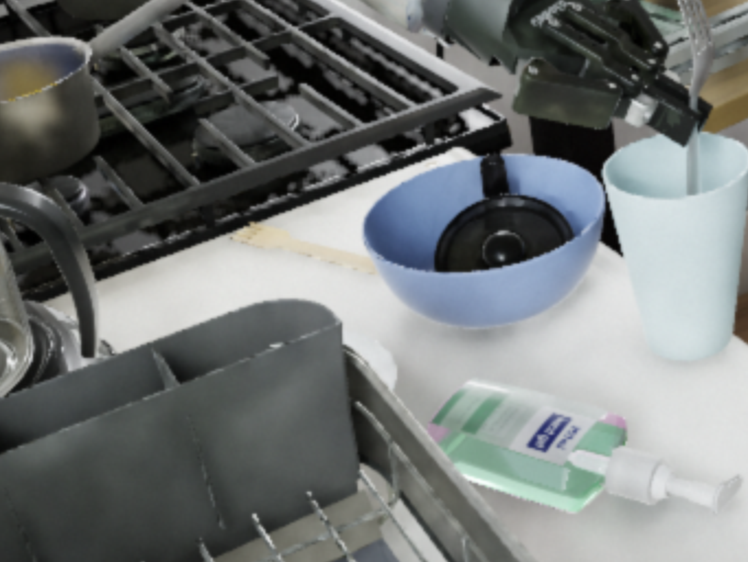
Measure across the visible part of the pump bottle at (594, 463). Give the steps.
Actual span: about 17.8 cm
Endpoints: (432, 417), (730, 502)
Span in pixels = sqrt((730 - 432)^2 + (502 - 417)^2) = 310 px
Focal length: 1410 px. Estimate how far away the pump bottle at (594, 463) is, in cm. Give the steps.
Depth = focal length * actual span / span in pixels = 1410 * 17.8 / 310 = 81.0 cm
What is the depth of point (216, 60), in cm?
141.4
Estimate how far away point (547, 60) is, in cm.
82.7
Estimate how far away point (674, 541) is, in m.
0.765
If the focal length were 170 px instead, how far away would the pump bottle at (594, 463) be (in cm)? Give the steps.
Depth = focal length * actual span / span in pixels = 170 * 17.8 / 310 = 9.8 cm
